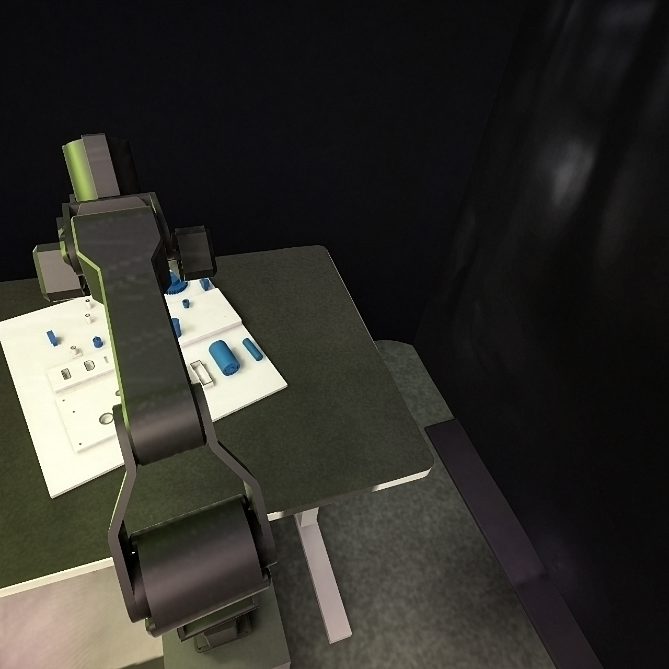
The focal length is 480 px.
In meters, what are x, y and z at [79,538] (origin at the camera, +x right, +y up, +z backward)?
(-0.339, -0.270, -0.634)

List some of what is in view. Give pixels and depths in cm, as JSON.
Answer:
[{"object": "large blue cylinder", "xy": [225, 357], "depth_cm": 81.8}]

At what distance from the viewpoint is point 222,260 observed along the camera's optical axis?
1053 millimetres

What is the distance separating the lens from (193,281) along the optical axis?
38.85 inches

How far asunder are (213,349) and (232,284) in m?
0.216

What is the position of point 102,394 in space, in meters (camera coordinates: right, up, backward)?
(-0.375, -0.097, -0.770)

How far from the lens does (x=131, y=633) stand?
1.044 metres

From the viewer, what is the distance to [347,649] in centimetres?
131.7

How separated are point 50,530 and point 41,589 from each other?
620mm

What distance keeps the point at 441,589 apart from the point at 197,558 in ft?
4.646

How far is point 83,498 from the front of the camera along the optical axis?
0.670 metres

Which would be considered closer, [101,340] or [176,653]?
[176,653]

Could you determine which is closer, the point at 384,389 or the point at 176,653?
the point at 176,653

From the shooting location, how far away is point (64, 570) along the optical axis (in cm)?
60.8

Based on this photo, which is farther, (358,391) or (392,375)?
(392,375)

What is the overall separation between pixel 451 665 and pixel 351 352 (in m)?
1.012

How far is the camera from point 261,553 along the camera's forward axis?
278mm

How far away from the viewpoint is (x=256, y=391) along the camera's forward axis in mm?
817
